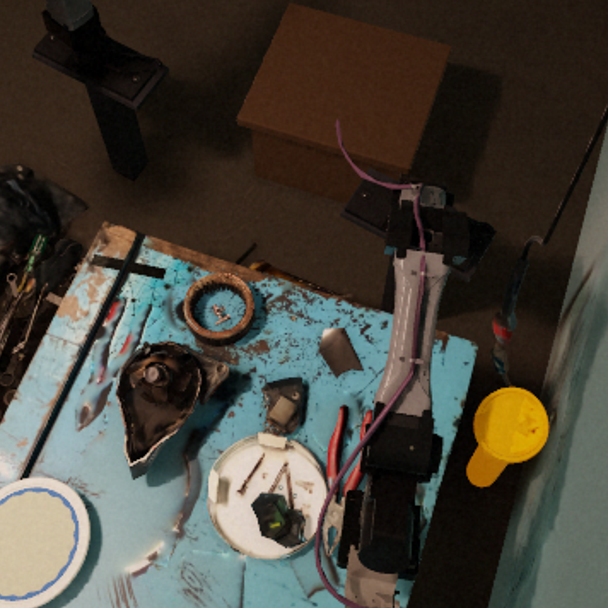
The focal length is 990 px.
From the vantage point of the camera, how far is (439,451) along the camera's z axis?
110.4cm

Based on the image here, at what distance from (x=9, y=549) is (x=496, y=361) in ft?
2.425

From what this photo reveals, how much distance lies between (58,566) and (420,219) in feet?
2.161

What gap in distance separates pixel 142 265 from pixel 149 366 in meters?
0.247

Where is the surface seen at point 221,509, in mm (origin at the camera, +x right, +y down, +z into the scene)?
(-114, 281, 1388)

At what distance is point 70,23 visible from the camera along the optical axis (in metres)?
1.507

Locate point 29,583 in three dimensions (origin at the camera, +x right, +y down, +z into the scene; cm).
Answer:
(-35.7, 36.2, 132.2)

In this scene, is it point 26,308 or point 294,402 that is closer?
point 294,402

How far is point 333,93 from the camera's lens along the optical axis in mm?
1812

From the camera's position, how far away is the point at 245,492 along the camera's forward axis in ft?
4.583

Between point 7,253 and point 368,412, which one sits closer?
point 368,412

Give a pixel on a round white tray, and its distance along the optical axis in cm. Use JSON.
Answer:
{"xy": [245, 532], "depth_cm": 137.6}

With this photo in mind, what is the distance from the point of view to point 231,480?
140.3 centimetres

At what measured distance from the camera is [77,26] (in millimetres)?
1523

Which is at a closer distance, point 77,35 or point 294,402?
point 294,402

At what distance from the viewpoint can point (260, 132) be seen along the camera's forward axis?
1.846 m

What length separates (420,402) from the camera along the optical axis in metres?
1.095

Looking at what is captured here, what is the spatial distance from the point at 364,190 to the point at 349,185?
0.347m
